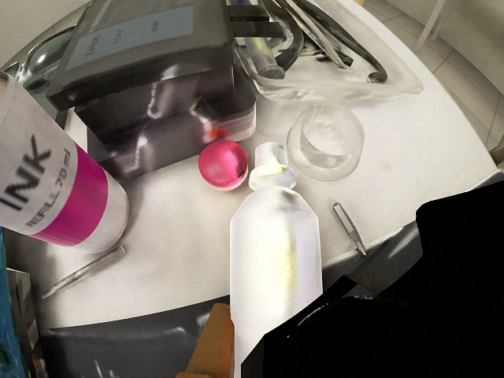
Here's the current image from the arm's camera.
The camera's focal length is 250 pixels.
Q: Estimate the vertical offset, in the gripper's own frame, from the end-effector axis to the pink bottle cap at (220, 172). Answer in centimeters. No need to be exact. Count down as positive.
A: -5
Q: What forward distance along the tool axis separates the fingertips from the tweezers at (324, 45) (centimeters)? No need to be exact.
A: 6
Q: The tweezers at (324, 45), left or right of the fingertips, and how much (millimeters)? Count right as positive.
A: +36
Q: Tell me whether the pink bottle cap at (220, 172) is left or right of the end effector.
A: left
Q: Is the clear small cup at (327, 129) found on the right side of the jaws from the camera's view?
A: yes
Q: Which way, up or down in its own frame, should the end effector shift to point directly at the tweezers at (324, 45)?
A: up
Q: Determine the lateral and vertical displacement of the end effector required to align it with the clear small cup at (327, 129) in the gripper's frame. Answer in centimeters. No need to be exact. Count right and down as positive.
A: +3, -7
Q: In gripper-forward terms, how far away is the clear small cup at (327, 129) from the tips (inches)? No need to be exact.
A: 2
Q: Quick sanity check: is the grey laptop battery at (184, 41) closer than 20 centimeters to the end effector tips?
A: yes
